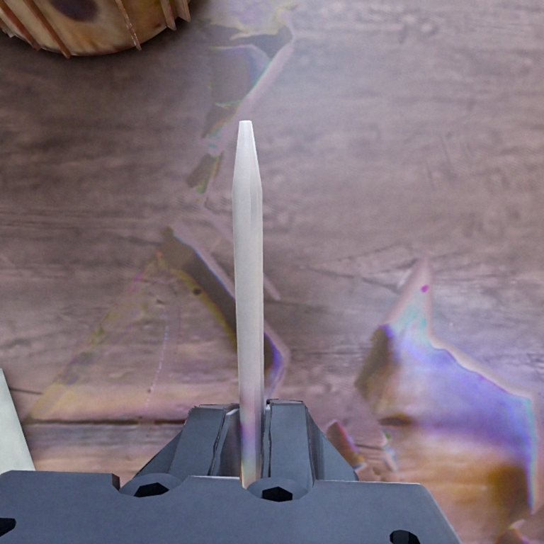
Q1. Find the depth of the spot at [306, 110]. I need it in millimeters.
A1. It's roughly 200 mm from the lens.

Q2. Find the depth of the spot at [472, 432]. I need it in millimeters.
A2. It's roughly 192 mm from the lens.

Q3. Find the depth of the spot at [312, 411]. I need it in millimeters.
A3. It's roughly 190 mm from the lens.

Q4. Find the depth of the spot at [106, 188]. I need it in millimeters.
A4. It's roughly 193 mm from the lens.

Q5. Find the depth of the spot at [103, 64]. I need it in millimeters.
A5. It's roughly 198 mm from the lens.

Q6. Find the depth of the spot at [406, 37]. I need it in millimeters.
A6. It's roughly 206 mm from the lens.

